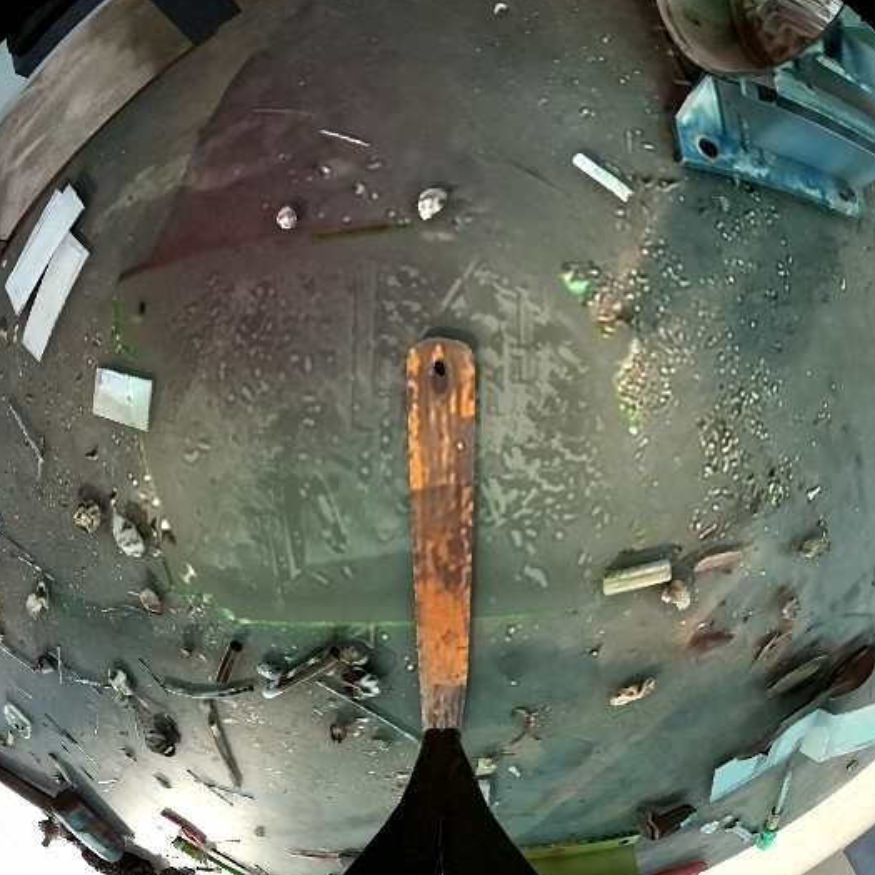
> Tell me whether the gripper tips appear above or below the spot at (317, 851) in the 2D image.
above
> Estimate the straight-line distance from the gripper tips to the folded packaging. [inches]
13 in
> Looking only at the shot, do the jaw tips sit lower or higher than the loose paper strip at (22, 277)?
lower
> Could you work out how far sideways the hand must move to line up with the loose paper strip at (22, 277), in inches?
left 8 in
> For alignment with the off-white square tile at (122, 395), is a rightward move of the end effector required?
no
